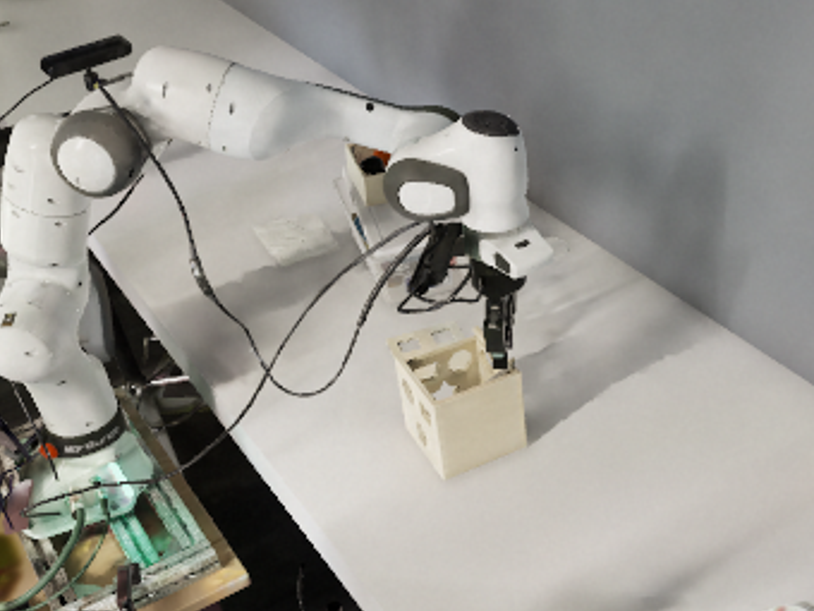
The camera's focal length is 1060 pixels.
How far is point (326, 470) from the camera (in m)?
1.60
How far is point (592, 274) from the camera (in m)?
1.95
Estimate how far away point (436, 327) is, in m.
1.85
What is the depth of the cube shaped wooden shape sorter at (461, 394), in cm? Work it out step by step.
True span ~ 18.4 cm
Edge pixels: (444, 347), (486, 461)
Apparent span = sqrt((486 - 444)**2 + (461 - 347)**2) = 121 px
Depth = focal length * true span / apparent span = 1060 * 18.4 / 121 = 161.2 cm
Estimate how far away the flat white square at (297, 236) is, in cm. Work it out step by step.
True span ~ 12.6 cm
Edge pixels: (265, 247), (325, 228)
Apparent span = sqrt((325 - 265)**2 + (247 - 228)**2) = 63 px
Depth = focal length * true span / apparent span = 1060 * 12.6 / 63 = 212.0 cm
